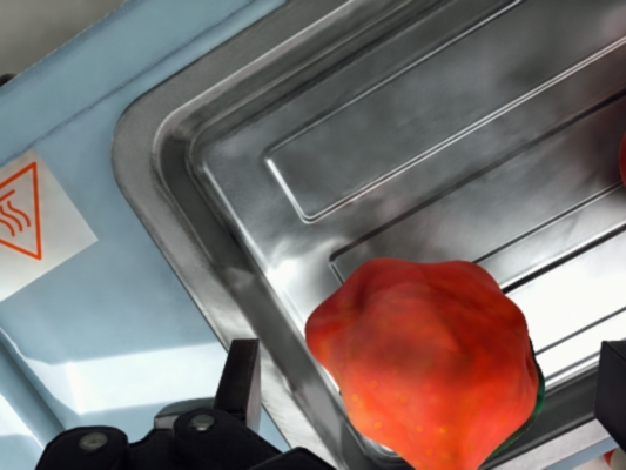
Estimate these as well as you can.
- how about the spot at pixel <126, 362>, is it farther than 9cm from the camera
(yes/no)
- yes
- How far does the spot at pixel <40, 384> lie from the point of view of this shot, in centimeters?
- 18.0cm
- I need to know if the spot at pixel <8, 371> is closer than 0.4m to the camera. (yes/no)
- yes
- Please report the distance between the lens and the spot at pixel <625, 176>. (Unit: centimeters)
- 15.7cm
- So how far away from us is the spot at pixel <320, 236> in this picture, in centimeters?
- 17.9cm
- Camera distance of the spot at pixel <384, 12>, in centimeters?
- 16.4cm
